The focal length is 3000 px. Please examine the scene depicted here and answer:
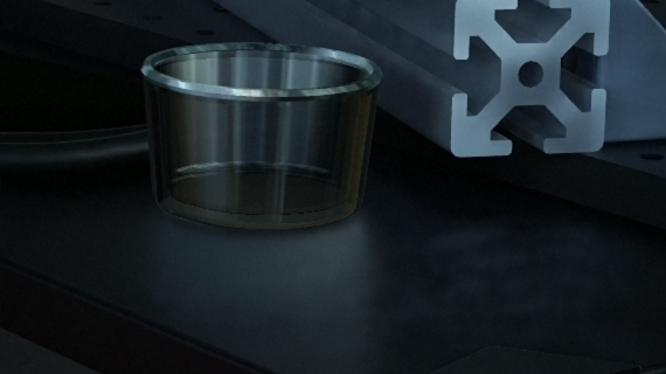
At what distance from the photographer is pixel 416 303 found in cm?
64.3

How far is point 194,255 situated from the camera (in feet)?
2.213

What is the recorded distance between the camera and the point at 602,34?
2.382 ft

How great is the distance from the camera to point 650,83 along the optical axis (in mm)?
738

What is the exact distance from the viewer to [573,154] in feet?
2.404

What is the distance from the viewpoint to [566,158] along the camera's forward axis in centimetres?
73.5

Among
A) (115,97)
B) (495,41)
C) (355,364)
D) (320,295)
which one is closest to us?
(355,364)

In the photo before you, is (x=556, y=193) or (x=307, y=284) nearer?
(x=307, y=284)

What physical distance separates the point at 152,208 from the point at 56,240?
0.037 m

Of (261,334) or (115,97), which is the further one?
(115,97)

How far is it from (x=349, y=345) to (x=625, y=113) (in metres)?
0.152

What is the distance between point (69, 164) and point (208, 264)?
7.8cm

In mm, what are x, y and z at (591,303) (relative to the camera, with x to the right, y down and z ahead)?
(56, 25, 648)

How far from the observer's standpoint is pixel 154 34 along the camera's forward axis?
860mm

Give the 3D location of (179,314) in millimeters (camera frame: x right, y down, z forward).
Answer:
(-32, 27, 628)

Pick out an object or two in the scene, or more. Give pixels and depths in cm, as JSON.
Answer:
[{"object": "clear cup", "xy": [212, 154], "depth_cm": 69.1}]

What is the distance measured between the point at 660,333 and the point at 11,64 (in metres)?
0.243

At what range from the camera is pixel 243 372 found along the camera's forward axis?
59.8 cm
